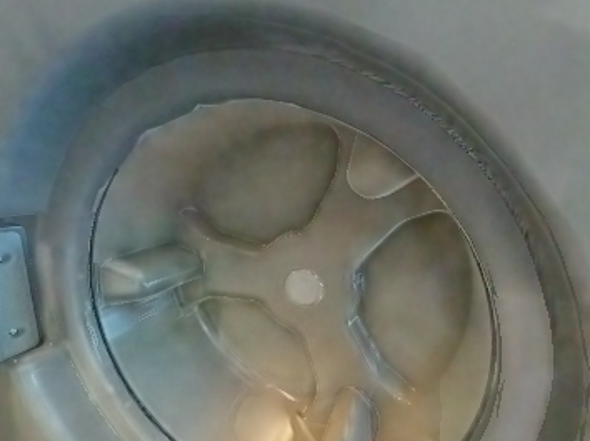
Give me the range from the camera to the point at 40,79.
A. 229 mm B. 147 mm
B. 147 mm
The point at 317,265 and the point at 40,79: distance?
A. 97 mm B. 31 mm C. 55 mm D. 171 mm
D. 171 mm
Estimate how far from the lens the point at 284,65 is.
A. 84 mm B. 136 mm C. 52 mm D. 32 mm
B. 136 mm
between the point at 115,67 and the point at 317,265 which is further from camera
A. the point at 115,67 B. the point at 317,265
B. the point at 317,265
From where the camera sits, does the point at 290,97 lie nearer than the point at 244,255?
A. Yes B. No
A. Yes
